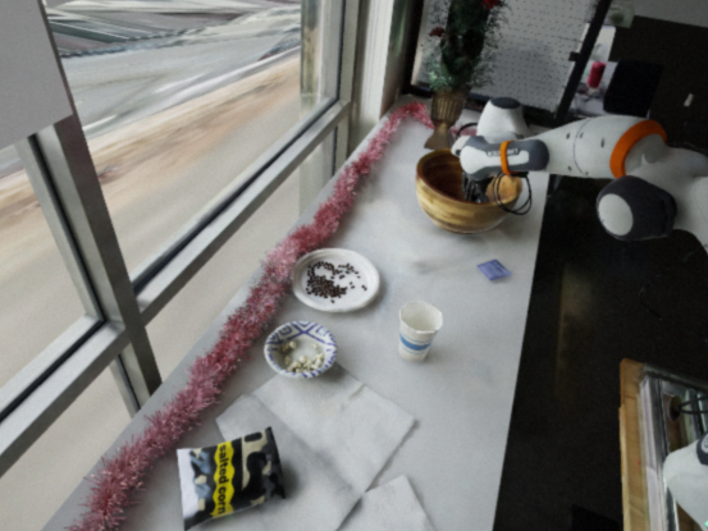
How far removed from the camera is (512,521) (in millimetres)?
1628

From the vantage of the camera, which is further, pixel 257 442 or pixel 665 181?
pixel 257 442

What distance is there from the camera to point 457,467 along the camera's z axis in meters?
0.88

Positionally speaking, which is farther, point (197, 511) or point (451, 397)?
point (451, 397)

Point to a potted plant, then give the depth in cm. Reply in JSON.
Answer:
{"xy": [457, 88], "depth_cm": 160.3}

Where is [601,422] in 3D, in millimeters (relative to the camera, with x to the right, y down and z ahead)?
(972, 618, 1928)

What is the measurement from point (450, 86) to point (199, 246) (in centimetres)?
98.1

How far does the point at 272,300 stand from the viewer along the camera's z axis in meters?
1.08

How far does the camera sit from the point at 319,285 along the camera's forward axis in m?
1.19

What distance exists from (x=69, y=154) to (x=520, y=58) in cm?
167.7

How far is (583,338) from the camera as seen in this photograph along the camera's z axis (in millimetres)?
2246

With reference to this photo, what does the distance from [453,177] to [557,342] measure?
1134mm

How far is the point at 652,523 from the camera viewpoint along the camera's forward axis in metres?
0.83

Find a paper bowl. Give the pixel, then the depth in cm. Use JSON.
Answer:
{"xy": [310, 332], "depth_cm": 105.7}

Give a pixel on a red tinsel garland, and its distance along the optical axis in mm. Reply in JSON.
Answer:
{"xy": [268, 294], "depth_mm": 1081}

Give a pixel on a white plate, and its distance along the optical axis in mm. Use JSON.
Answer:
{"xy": [347, 301], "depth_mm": 1158}

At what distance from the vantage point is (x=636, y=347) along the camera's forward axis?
2.23 m

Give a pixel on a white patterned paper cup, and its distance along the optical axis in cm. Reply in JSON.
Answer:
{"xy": [416, 323], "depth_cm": 105.6}

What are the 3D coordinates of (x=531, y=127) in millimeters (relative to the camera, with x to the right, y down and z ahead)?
(717, -558, 1947)

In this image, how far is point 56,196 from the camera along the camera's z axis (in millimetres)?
776

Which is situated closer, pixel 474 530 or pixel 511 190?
pixel 474 530

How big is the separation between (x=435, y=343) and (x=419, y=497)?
0.34 m

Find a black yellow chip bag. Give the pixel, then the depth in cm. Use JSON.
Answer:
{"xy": [237, 467], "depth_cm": 79.7}
